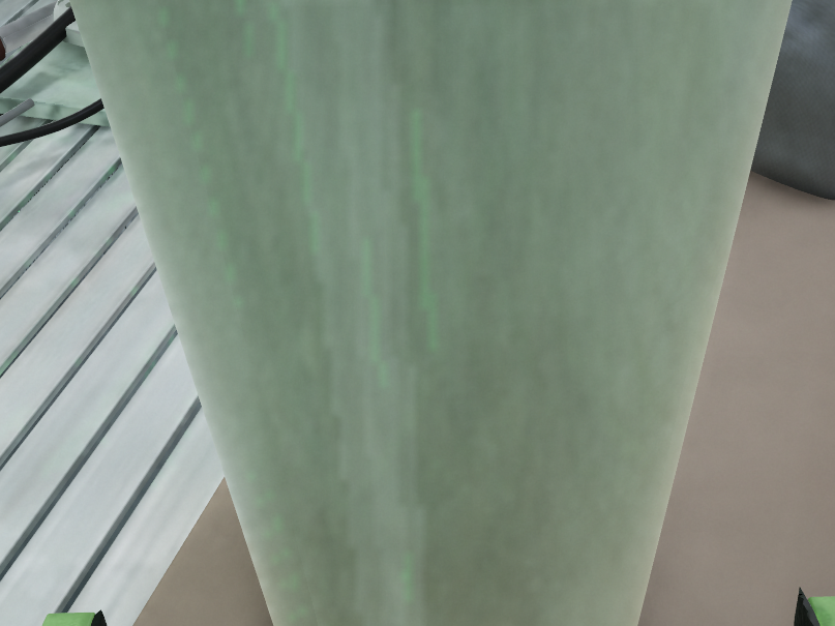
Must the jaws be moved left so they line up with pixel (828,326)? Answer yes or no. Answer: no
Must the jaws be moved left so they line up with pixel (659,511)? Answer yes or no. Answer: no
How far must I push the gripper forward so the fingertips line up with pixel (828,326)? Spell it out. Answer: five inches
